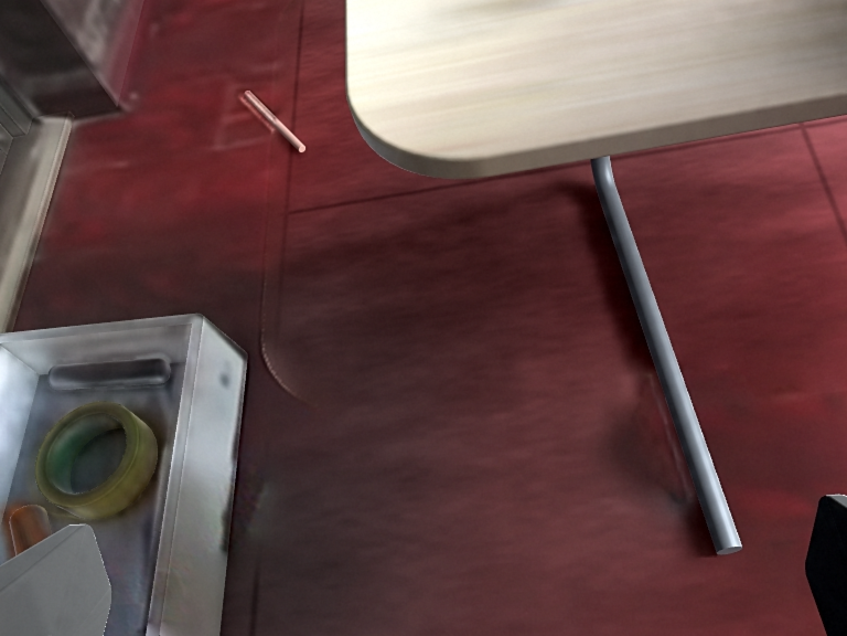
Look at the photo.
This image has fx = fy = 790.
true width of the yellow-green tape roll at (77, 432) - 11.8 cm
distance camera to the yellow-green tape roll at (77, 432) - 81.7 cm
